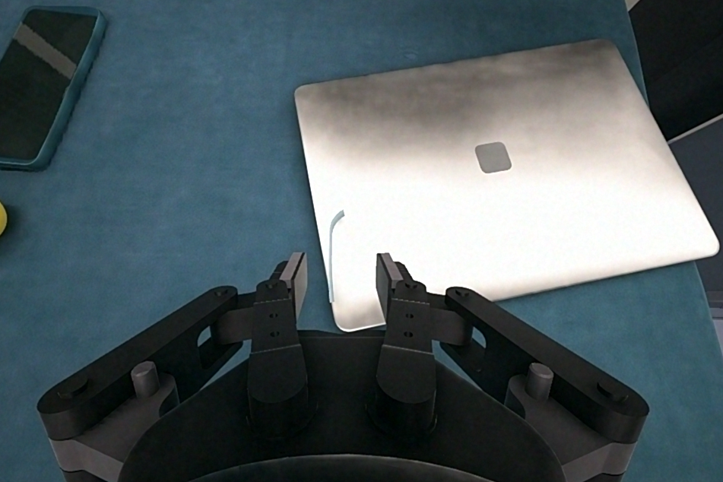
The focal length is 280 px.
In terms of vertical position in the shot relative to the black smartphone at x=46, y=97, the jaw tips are further down.
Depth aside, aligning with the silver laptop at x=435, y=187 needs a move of 7.5 centimeters to the right and 3.6 centimeters up.
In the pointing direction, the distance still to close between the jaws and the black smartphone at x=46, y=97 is 13.1 centimeters.
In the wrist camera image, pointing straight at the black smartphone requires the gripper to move up.
